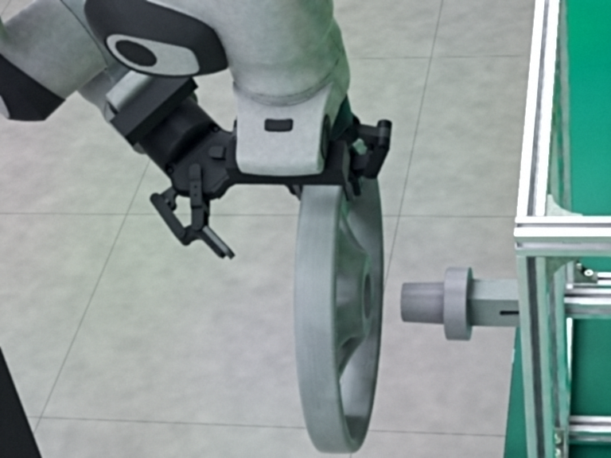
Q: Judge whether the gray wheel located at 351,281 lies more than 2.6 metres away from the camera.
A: Nope
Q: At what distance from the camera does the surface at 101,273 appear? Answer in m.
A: 3.00 metres
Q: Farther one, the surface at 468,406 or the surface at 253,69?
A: The surface at 468,406
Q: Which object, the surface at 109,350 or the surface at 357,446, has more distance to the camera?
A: The surface at 109,350
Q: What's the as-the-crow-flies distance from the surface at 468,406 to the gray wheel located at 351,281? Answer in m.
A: 1.32 metres
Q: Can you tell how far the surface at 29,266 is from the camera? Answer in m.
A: 3.05 metres
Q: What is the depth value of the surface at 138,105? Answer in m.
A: 1.43 metres
